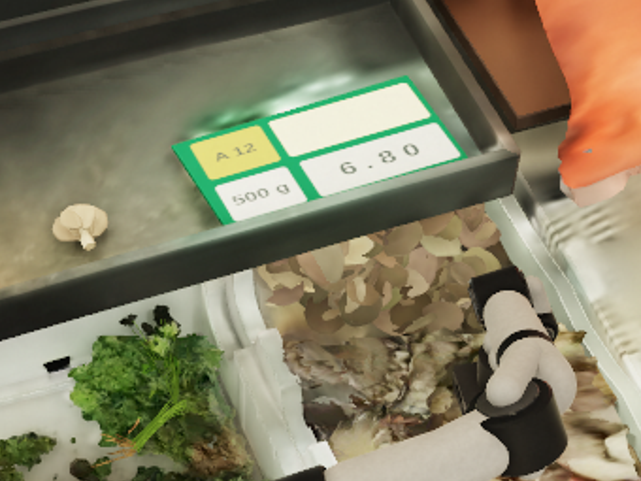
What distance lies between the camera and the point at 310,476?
1648 mm

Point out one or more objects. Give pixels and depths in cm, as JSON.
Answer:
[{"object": "dark grey shelf", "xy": [91, 97], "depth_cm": 227.8}]

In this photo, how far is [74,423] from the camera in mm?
2343

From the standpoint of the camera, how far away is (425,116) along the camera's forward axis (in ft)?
7.46

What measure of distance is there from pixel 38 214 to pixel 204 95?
0.28 m

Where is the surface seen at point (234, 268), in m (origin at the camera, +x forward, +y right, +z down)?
(2.125, -0.104, 0.034)

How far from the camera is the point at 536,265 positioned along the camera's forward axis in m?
2.32

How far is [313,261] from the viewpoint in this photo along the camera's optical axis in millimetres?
2305

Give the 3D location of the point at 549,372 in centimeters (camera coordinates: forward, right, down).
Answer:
(171.2, 22.6, 13.0)

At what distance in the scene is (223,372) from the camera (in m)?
2.36

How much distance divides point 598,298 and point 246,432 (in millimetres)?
497

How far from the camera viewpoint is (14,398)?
235.1 cm

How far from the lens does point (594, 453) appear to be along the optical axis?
83.36 inches
